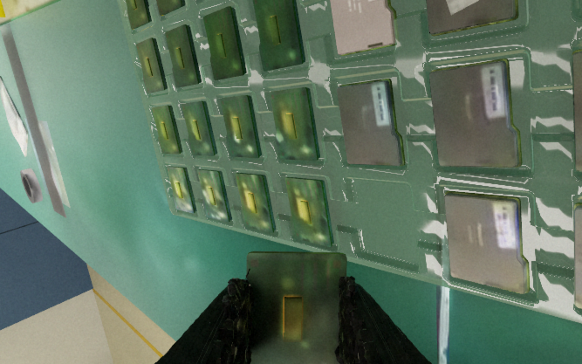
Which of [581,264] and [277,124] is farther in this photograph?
[277,124]

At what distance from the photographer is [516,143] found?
114 mm

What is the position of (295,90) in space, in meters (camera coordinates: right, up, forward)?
(0.002, 0.038, 0.170)

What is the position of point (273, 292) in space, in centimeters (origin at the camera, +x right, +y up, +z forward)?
(-0.4, -2.6, 9.6)

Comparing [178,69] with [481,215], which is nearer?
[481,215]

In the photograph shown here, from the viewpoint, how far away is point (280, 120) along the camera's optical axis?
0.597 ft

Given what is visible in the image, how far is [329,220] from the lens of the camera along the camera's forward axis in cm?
18.1

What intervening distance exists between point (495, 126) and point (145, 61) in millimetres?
211

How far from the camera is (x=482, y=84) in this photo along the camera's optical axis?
115 mm

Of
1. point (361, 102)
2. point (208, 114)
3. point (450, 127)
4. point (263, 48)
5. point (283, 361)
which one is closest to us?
point (283, 361)

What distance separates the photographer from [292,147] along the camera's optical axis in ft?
0.595

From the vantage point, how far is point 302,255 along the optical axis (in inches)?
3.73

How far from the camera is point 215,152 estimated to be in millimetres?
232

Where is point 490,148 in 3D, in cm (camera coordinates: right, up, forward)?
(5.8, 1.0, 11.8)

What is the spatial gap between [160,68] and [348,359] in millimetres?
215

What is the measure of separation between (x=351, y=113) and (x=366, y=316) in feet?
0.300

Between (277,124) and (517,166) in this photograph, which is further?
(277,124)

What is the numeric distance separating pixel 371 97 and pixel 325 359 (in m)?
0.087

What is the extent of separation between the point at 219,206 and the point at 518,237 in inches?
6.44

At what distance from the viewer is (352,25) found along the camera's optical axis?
0.459ft

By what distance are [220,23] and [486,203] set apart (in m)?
0.141

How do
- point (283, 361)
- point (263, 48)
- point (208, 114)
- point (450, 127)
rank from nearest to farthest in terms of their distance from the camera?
point (283, 361) < point (450, 127) < point (263, 48) < point (208, 114)

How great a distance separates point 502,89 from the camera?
111 millimetres
